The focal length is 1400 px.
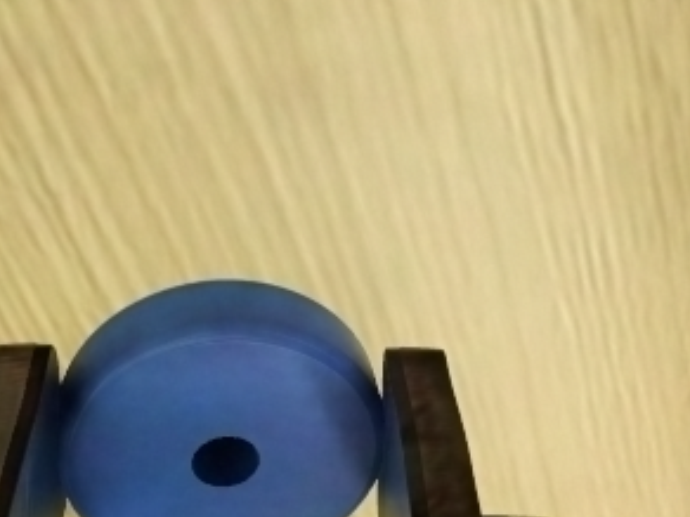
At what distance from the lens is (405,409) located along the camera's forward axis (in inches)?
5.66

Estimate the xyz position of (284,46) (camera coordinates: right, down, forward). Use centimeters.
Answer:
(-1.1, -3.7, 24.8)

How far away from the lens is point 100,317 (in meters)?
0.275

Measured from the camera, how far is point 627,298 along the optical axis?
0.288m

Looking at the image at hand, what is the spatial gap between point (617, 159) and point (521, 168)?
19mm

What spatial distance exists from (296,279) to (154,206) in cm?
3.3

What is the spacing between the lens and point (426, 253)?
0.276 m

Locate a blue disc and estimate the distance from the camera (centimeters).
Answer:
[168,393], 14.8 centimeters

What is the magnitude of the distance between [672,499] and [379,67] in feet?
0.432

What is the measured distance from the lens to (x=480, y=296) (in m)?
0.284

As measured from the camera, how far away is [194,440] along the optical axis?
15.2 cm

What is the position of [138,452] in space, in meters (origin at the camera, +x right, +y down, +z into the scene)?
(-0.023, 0.021, 0.152)

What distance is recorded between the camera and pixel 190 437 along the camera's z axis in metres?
0.152

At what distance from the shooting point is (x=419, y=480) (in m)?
0.134

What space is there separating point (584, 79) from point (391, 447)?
126 millimetres
